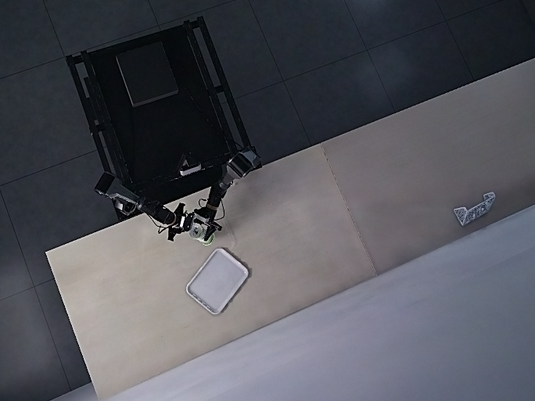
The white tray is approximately 0.9 feet in width.
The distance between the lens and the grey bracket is 10.9 feet.
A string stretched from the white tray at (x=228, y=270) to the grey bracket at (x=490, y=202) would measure 4.4 feet.
